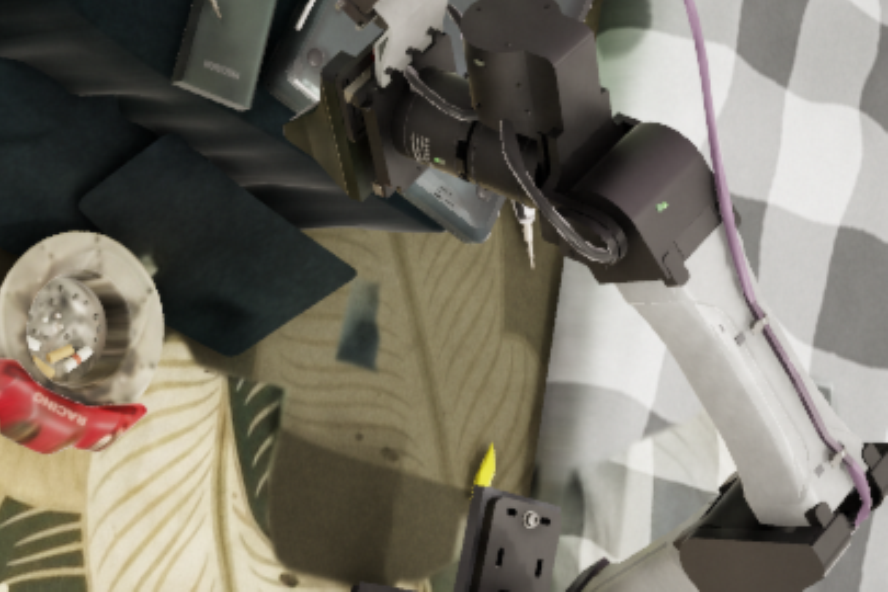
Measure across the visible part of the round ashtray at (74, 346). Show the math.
Real span ≈ 16.5 cm
Edge pixels: (37, 453), (112, 239)
Apparent span = √((112 - 37)² + (453 - 239)²) = 227 px
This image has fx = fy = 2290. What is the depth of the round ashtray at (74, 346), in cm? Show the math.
Depth = focal length · real span / apparent span = 2290 · 16.5 / 227 = 166.5 cm
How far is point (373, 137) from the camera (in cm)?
134.7
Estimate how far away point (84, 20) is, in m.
1.502
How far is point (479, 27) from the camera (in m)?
1.258
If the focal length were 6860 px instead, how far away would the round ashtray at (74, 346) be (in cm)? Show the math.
Depth = focal length · real span / apparent span = 6860 · 16.5 / 227 = 498.6 cm
